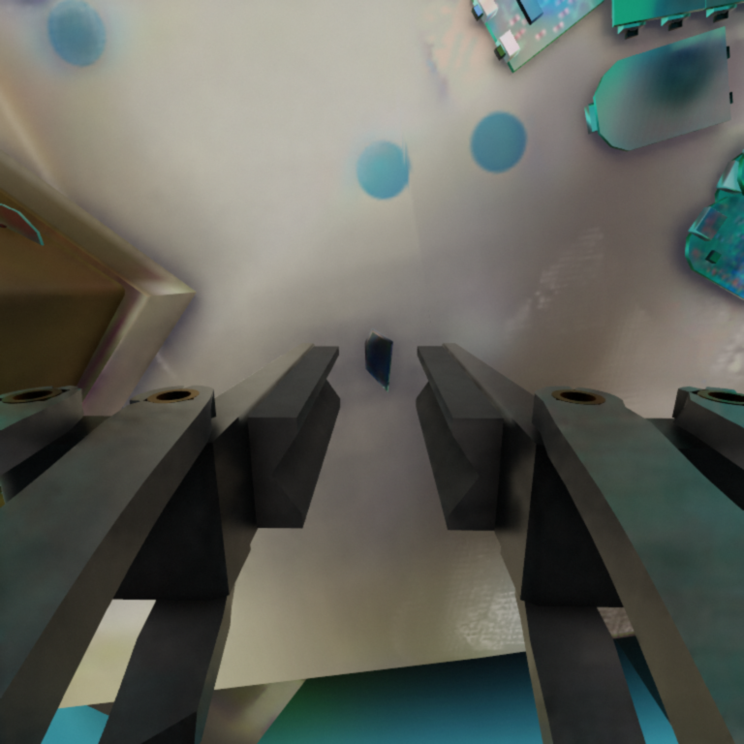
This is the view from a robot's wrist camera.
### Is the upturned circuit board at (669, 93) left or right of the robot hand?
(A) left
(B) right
(B)

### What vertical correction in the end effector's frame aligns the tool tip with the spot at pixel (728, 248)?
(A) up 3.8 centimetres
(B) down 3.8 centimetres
(A)

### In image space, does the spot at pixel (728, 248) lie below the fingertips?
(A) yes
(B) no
(B)

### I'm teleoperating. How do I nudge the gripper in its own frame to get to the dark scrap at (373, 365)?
Left 0.2 centimetres, up 0.0 centimetres and forward 1.5 centimetres.

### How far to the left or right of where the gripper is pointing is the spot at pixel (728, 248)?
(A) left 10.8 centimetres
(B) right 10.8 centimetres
(B)

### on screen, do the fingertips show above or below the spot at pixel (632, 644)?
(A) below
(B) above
(B)

